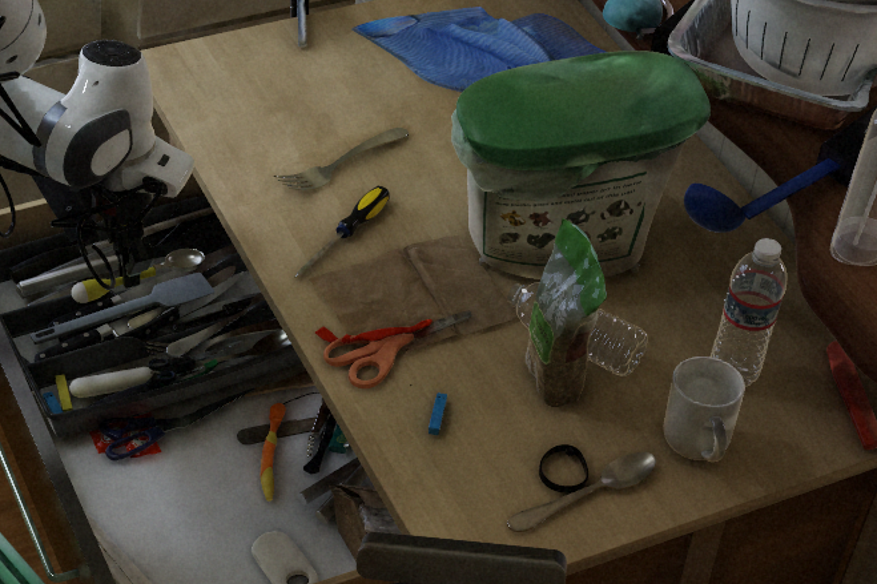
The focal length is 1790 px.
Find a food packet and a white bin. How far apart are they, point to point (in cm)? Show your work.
Food packet: pixel (579, 280), depth ≈ 197.2 cm
White bin: pixel (568, 135), depth ≈ 208.0 cm
Difference across the image ≈ 18.0 cm
Depth difference = 208.0 - 197.2 = 10.8 cm
Total distance = √(difference across the image² + depth difference²) = √(18.0² + 10.8²) = 21.0 cm
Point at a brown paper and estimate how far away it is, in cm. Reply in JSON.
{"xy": [379, 298], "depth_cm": 220.1}
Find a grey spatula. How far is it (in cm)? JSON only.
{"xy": [193, 282], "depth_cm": 246.2}
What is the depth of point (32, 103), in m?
2.051
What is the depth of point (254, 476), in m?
2.264
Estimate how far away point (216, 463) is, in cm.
227.8
